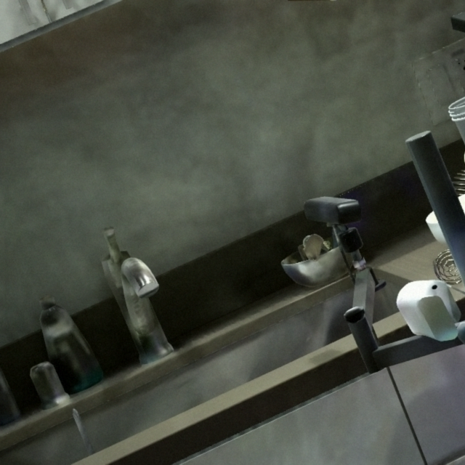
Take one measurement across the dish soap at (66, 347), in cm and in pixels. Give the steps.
True span: about 16.0 cm
Edges: (42, 298), (87, 388)
Apparent span = sqrt((87 - 42)^2 + (388 - 298)^2) = 101 px
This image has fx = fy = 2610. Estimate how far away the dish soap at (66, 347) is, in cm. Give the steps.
Distance from the camera = focal length * true span / apparent span = 2610 * 16.0 / 101 = 413.5 cm
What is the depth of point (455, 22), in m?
3.992
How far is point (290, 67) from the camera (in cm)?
430.5
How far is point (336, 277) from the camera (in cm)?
420.6
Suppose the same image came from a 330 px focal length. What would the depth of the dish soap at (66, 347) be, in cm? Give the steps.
Distance from the camera = focal length * true span / apparent span = 330 * 16.0 / 101 = 52.3 cm
